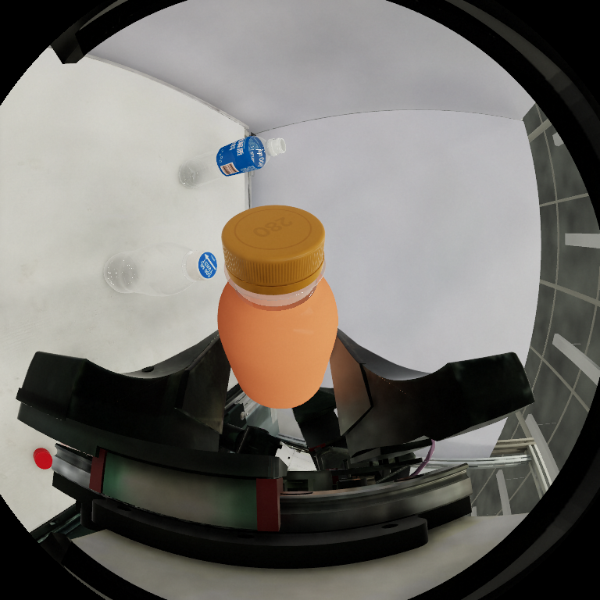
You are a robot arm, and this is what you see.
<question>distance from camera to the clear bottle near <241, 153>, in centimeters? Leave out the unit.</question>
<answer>34.1</answer>
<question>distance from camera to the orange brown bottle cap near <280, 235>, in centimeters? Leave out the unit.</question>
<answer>8.5</answer>
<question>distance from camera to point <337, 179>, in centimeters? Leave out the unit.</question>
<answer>59.4</answer>
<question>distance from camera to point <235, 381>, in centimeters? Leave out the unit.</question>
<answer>60.7</answer>
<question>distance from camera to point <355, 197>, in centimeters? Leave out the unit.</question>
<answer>58.9</answer>
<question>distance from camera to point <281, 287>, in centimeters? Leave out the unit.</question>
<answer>8.4</answer>
